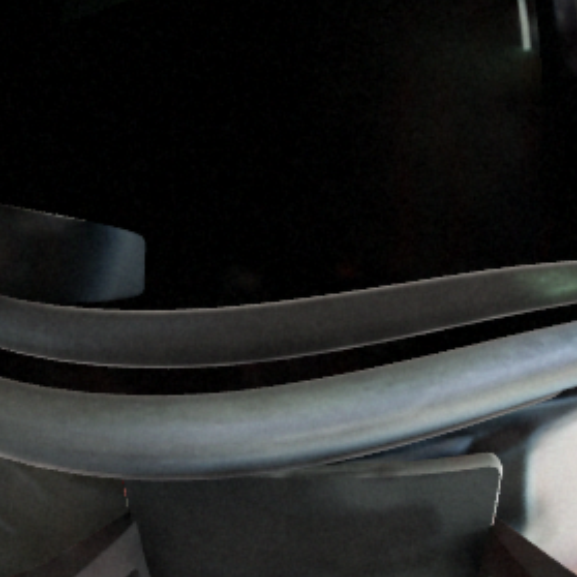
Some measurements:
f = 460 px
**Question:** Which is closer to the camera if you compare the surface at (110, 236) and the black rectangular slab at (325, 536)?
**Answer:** the black rectangular slab at (325, 536)

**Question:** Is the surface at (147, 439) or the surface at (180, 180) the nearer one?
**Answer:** the surface at (147, 439)

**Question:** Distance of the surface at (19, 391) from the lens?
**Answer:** 0.074 m

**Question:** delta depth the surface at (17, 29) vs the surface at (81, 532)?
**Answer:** 0.617 m

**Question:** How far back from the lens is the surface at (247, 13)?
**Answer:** 0.703 m

